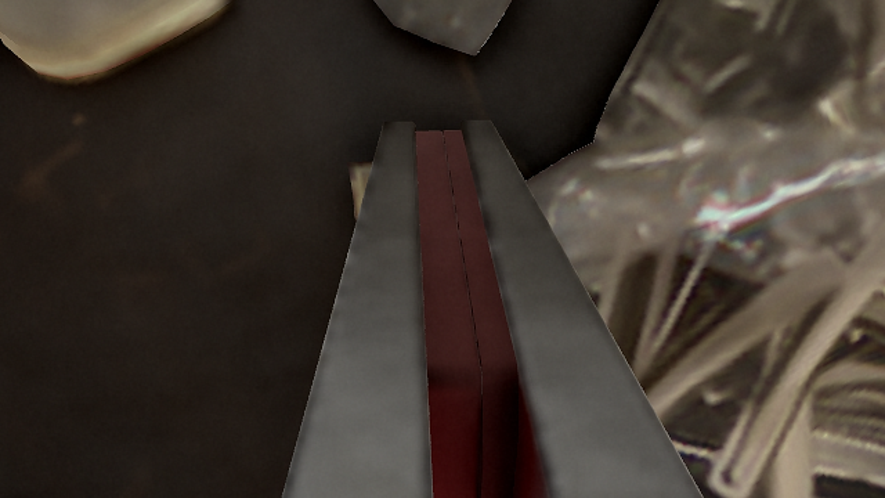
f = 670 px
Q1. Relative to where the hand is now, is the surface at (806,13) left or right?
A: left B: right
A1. B

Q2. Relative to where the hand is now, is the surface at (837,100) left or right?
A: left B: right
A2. B

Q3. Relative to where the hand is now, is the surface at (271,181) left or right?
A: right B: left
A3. B

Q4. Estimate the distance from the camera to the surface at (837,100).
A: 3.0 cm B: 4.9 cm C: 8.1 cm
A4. C

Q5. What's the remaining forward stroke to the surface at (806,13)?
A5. 1.3 cm

